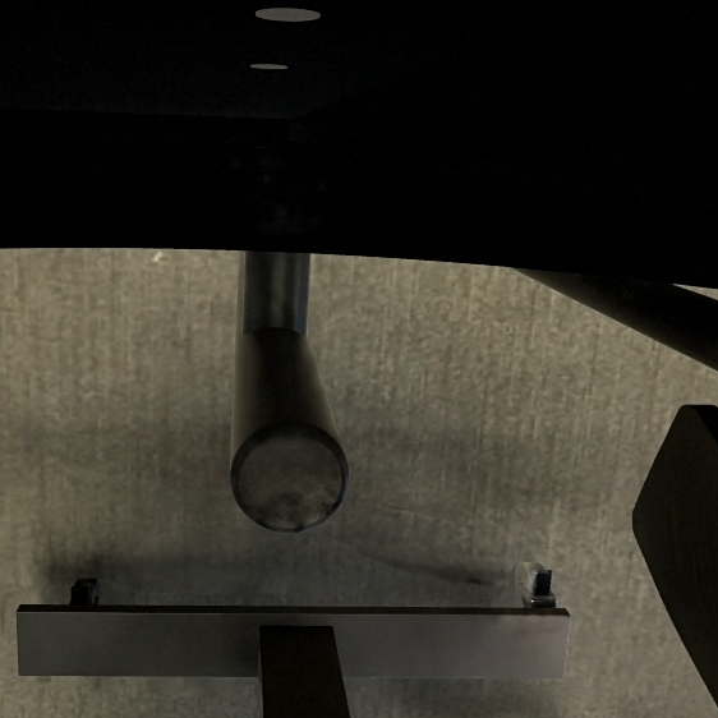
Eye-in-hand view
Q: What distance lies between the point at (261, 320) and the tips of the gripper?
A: Around 1.2 centimetres.
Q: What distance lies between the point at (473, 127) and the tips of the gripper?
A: Around 7.1 centimetres.
